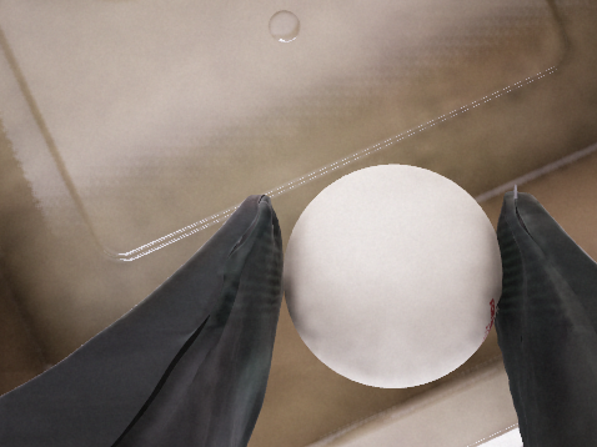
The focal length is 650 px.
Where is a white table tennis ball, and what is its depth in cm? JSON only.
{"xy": [386, 296], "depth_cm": 10.0}
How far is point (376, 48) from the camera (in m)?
0.22
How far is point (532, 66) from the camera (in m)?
0.22
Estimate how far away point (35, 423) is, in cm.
5.9
